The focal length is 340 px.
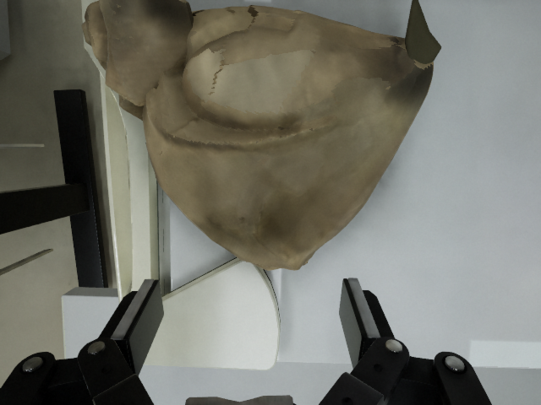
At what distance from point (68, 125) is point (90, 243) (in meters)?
0.347

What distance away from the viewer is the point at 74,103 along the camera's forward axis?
950 millimetres

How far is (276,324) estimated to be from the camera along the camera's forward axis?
20.5cm

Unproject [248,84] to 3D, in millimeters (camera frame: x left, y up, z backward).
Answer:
(9, 49, -140)

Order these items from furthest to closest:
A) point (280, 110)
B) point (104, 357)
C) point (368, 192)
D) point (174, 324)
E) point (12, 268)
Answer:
point (12, 268) → point (174, 324) → point (368, 192) → point (280, 110) → point (104, 357)

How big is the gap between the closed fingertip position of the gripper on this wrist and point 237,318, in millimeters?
47

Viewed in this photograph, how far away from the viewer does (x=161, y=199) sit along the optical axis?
21.9 cm

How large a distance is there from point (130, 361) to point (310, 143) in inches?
4.31

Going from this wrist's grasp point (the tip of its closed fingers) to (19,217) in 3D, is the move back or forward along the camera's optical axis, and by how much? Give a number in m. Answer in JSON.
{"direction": "forward", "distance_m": 0.546}

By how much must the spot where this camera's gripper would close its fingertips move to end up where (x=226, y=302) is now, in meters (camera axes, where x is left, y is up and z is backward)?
(0.018, -0.021, -0.032)

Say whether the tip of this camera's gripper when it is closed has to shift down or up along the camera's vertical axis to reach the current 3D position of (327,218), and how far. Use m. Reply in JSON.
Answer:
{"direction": "up", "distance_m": 0.032}

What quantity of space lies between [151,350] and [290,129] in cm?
16.2

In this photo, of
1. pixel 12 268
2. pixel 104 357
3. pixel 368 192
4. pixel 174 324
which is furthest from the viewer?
pixel 12 268

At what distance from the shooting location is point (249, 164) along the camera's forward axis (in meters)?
0.144

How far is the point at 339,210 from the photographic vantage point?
0.538 ft

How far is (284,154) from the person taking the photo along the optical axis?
5.54 inches

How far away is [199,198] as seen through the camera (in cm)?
15.9

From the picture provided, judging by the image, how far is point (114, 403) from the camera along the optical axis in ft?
0.298

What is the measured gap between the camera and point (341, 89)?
5.47 inches

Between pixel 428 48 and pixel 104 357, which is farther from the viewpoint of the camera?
pixel 428 48

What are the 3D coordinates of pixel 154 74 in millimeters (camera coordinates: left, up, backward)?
(54, 60, -158)

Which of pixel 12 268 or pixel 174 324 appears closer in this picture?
pixel 174 324

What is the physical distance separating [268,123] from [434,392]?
113 millimetres

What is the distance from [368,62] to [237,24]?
6.0cm

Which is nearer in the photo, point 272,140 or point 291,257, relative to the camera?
point 272,140

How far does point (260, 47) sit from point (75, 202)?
94.5cm

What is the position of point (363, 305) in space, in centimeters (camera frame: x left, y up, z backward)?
(-3.8, -4.2, -13.7)
